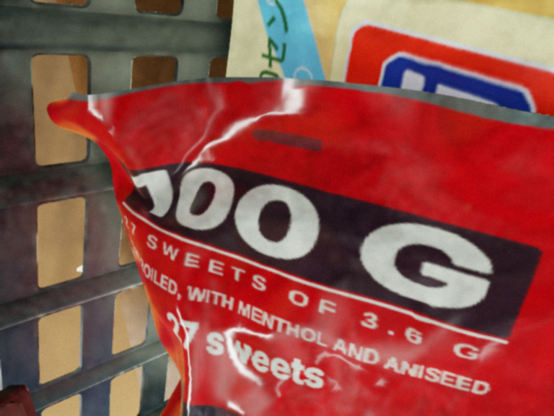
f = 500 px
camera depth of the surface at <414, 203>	0.076 m.
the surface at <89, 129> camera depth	0.094 m.
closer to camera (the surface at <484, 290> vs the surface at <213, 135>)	The surface at <484, 290>.
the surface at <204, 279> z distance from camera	0.095 m.
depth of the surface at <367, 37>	0.092 m.
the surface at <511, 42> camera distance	0.076 m.
